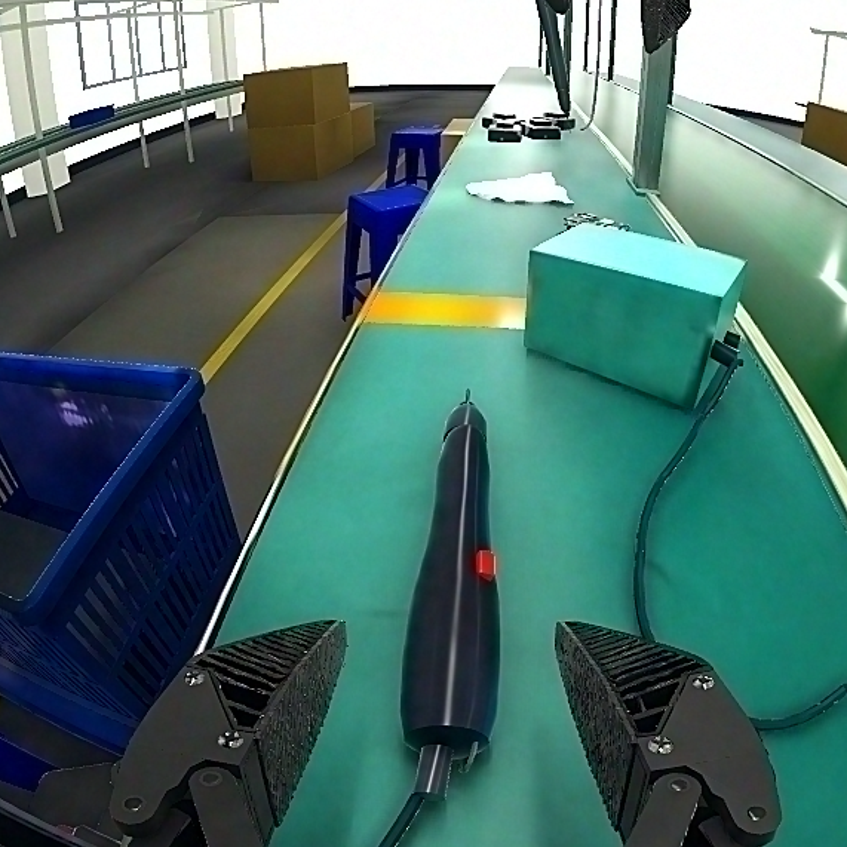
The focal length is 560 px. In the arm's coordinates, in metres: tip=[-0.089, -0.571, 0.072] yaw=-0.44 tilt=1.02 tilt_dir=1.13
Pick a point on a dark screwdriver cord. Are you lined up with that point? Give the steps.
Dark screwdriver cord: pixel (770, 724)
Where the gripper would land if lowered vertically: (452, 687)
Offset right in the image ~ 0.141 m
Offset up in the image ~ -0.019 m
Image right, in the arm's axes = (cos(yaw), sin(yaw)) = (cos(-0.44), sin(-0.44)) = (0.905, -0.426)
Image up, in the arm's axes = (-sin(yaw), cos(yaw)) = (0.426, 0.905)
Move = offset right * image right + offset up * image up = 0.141 * (0.905, -0.426) + (-0.019) * (0.426, 0.905) = (0.120, -0.077) m
New position = tip + move = (-0.089, -0.571) + (0.120, -0.077) = (0.031, -0.648) m
Length of the move = sqrt(0.120**2 + (-0.077)**2) = 0.143 m
Lined up (within 0.02 m)? 0.143 >= 0.02, so no
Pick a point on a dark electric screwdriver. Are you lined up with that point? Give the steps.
Dark electric screwdriver: pixel (447, 660)
Where the gripper would land if lowered vertically: (452, 687)
Offset right in the image ~ -0.002 m
Offset up in the image ~ 0.011 m
Image right, in the arm's axes = (cos(yaw), sin(yaw)) = (cos(-0.44), sin(-0.44)) = (0.905, -0.426)
Image up, in the arm's axes = (-sin(yaw), cos(yaw)) = (0.426, 0.905)
Move = offset right * image right + offset up * image up = -0.002 * (0.905, -0.426) + 0.011 * (0.426, 0.905) = (0.003, 0.011) m
New position = tip + move = (-0.089, -0.571) + (0.003, 0.011) = (-0.086, -0.560) m
Length of the move = sqrt(0.003**2 + 0.011**2) = 0.011 m
Lined up (within 0.02 m)? 0.011 < 0.02, so yes
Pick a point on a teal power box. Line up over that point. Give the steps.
Teal power box: pixel (632, 284)
Where the gripper would land if lowered vertically: (452, 687)
Offset right in the image ~ 0.121 m
Offset up in the image ~ 0.256 m
Image right, in the arm's axes = (cos(yaw), sin(yaw)) = (cos(-0.44), sin(-0.44)) = (0.905, -0.426)
Image up, in the arm's axes = (-sin(yaw), cos(yaw)) = (0.426, 0.905)
Move = offset right * image right + offset up * image up = 0.121 * (0.905, -0.426) + 0.256 * (0.426, 0.905) = (0.219, 0.180) m
New position = tip + move = (-0.089, -0.571) + (0.219, 0.180) = (0.130, -0.391) m
Length of the move = sqrt(0.219**2 + 0.180**2) = 0.283 m
Already lined up (within 0.02 m)? 0.283 >= 0.02, so no
